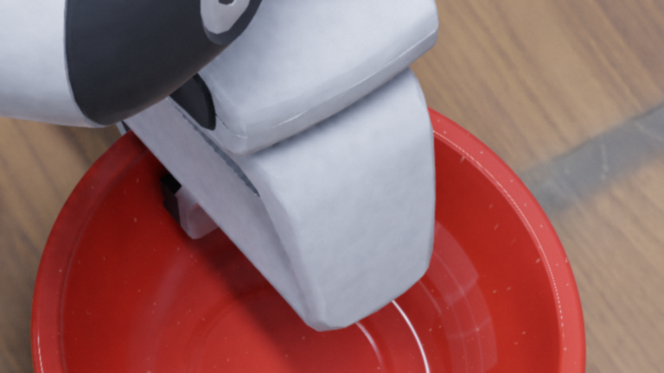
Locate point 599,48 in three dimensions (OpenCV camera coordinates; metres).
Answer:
(0.097, -0.050, 0.892)

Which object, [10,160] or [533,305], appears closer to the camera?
[533,305]

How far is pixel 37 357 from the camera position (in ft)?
2.280

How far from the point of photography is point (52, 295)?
27.66 inches

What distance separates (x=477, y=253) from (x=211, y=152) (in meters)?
0.127

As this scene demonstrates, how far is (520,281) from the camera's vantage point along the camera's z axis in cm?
74.5

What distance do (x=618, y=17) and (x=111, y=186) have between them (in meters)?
0.253

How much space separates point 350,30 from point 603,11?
1.012ft

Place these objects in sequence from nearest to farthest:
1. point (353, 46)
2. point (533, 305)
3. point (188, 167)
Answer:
point (353, 46) → point (188, 167) → point (533, 305)

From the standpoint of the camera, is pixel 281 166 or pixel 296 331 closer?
pixel 281 166

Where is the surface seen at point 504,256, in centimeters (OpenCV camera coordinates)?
(5.2, 2.1, 74.9)

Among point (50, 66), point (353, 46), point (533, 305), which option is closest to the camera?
point (50, 66)

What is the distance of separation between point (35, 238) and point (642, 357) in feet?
0.690

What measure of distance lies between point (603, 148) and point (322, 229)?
0.267 meters

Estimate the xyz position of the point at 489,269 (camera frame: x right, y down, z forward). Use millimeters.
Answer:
(48, 26, 756)

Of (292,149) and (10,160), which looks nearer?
(292,149)

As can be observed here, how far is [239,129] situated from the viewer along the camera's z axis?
0.597m

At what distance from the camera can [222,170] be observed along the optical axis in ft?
2.171

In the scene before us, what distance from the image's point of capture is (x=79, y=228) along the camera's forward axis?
71.2cm

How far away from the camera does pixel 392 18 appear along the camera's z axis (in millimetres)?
610

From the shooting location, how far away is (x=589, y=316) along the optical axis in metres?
0.846

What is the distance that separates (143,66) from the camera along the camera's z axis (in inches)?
20.06

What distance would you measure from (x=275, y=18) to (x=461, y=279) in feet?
0.604
